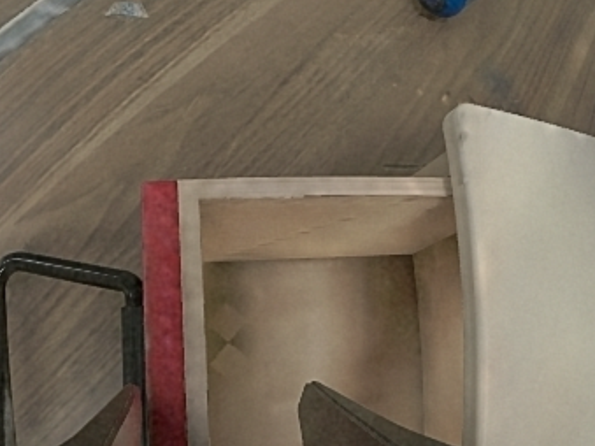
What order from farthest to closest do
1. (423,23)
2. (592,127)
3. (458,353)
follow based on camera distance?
(592,127) → (423,23) → (458,353)

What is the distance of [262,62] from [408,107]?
85mm

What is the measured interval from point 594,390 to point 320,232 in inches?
4.10

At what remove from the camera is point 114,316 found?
19.3 centimetres

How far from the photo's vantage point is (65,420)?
0.174 meters

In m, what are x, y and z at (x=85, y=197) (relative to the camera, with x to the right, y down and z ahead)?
(-0.094, -0.012, 0.202)

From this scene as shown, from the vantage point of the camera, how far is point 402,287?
8.58 inches

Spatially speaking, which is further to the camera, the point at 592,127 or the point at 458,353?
the point at 592,127

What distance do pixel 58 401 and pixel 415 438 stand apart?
0.539ft

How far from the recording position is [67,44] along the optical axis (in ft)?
0.719

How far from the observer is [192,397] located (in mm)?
107

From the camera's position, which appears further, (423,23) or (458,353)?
(423,23)

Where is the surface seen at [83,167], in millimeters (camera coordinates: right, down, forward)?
(-96, -26, 205)

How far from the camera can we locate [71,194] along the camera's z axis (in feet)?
0.657

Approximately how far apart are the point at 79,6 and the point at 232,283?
170 mm

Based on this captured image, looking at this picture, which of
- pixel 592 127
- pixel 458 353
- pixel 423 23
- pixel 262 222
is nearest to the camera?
pixel 262 222

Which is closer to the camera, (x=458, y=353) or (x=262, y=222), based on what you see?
(x=262, y=222)

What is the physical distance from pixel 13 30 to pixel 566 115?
0.357 meters

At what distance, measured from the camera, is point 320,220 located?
0.151 m

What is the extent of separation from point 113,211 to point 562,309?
179 millimetres

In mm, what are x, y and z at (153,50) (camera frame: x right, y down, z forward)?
(-70, -90, 232)

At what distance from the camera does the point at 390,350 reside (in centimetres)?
20.9

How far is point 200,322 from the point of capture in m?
0.112
